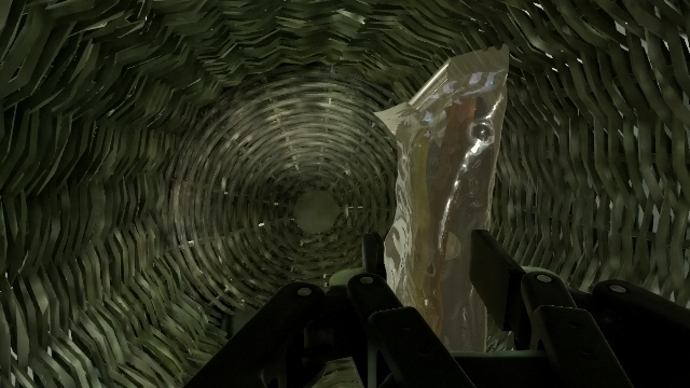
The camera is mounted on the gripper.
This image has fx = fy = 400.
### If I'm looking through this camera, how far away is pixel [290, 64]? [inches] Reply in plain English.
The distance between the lens and pixel [290, 64] is 9.3 in.

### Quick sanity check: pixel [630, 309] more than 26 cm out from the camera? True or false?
False

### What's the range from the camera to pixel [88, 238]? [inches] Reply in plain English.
The distance between the lens and pixel [88, 238] is 6.6 in.

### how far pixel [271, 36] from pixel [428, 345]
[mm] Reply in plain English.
The Euclidean distance from pixel [271, 36] to pixel [428, 345] measures 159 mm.

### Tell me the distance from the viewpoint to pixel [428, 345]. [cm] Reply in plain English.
Pixel [428, 345] has a depth from the camera of 8.4 cm.

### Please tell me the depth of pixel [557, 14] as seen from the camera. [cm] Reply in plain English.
Pixel [557, 14] has a depth from the camera of 12.9 cm.

